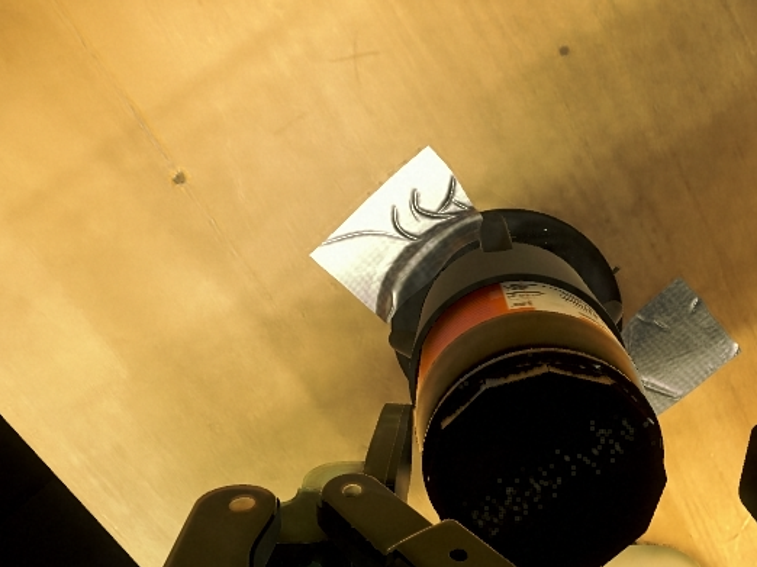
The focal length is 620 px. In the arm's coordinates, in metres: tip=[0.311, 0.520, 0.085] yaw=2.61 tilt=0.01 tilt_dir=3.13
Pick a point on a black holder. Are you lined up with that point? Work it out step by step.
Black holder: at (443, 241)
Where the gripper would land: (523, 314)
Gap right in the picture ≈ -0.038 m
Gap up in the picture ≈ 0.031 m
Picture right, in the arm's axes = (cos(yaw), sin(yaw)) = (cos(2.61), sin(2.61)) = (-0.862, 0.507)
Picture up, in the arm's axes = (-sin(yaw), cos(yaw)) = (-0.507, -0.862)
Move = gap right × picture right + gap up × picture up = -0.038 × (-0.862, 0.507) + 0.031 × (-0.507, -0.862) = (0.017, -0.046) m
Target = tip + move = (0.311, 0.520) + (0.017, -0.046) = (0.328, 0.474) m
Distance to move = √(0.017² + (-0.046)²) = 0.049 m
Lined up (within 0.02 m)? 0.049 ≥ 0.02, so no
